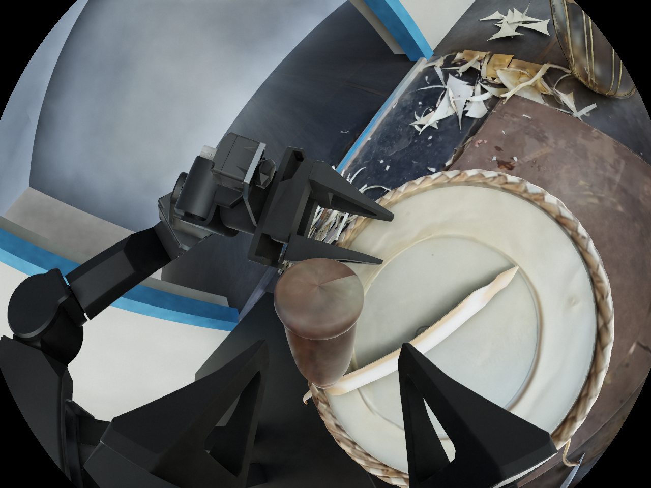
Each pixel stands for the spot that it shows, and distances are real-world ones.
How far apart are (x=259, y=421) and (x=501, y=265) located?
488 millimetres

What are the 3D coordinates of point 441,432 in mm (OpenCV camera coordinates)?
(86, 140, 124)

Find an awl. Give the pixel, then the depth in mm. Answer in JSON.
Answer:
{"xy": [314, 339], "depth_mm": 82}

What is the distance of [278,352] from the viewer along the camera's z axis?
1.319 ft

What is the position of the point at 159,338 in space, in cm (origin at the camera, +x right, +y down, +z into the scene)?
(-69.5, 39.6, 78.7)

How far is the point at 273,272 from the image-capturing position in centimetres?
89.6

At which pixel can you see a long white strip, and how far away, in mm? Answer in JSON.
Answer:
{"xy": [423, 343], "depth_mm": 155}

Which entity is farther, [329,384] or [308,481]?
[308,481]

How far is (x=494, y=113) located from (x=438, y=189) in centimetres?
51.5

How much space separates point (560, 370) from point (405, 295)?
138 millimetres

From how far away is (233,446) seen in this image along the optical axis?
65mm

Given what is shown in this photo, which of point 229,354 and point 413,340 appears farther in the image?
point 229,354

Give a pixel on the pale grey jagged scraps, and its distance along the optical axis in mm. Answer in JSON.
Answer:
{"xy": [496, 36], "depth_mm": 472}

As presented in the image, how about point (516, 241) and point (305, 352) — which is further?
point (516, 241)

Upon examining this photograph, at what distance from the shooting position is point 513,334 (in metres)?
0.12

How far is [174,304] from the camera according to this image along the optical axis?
0.78 m

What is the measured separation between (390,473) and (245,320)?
1.474 feet

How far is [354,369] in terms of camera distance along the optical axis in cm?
19.6

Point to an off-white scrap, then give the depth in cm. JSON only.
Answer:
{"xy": [441, 111], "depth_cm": 59.2}

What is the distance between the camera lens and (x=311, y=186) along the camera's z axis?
7.65 inches

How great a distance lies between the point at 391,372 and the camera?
0.17 m
